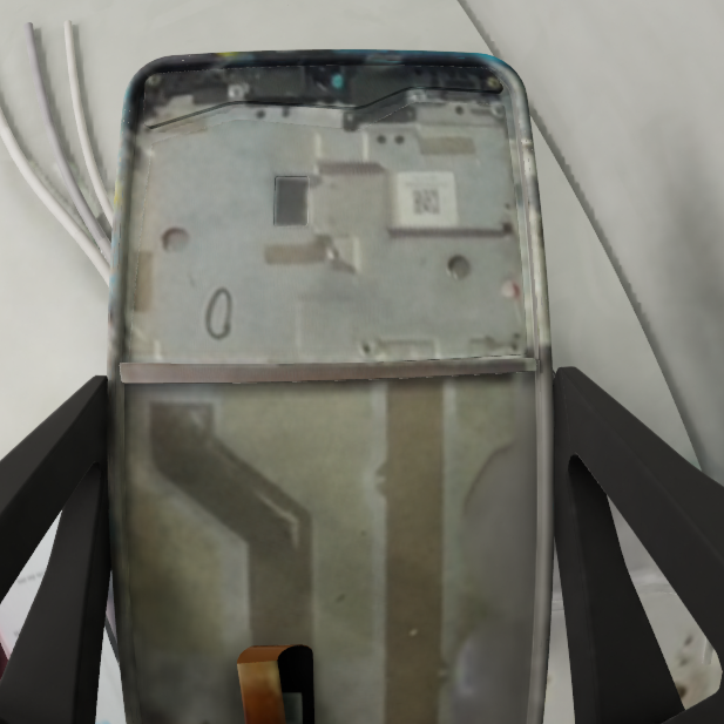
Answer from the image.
<question>Estimate the real-world distance between the surface at (166, 212) and the surface at (236, 607). Report lengths in inches. Format: JSON</question>
<answer>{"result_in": 2.8}</answer>
<question>In this picture, how far from the camera is the surface at (579, 554) in inches? Format: JSON</question>
<answer>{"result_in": 3.7}</answer>
<question>Estimate the real-world distance between the surface at (68, 602) and the surface at (579, 554). Report lengths in inches. Format: JSON</question>
<answer>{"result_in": 3.2}</answer>
<question>I'd like to know the distance between the surface at (305, 153) and the surface at (220, 550). Report lengths in inches. Format: JSON</question>
<answer>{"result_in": 2.8}</answer>
<question>Depth reading at the surface at (305, 153) in inches? Format: JSON</question>
<answer>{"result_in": 4.2}</answer>
<question>How far is the surface at (68, 602) from me, looking through this camera in inches? Format: JSON</question>
<answer>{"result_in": 3.5}</answer>
<question>Compute the depth of the surface at (166, 212) in camera coordinates. Report lengths in inches. Format: JSON</question>
<answer>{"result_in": 4.1}</answer>
<question>What depth does the camera see the surface at (236, 607) at in inches? Format: JSON</question>
<answer>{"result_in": 4.0}</answer>
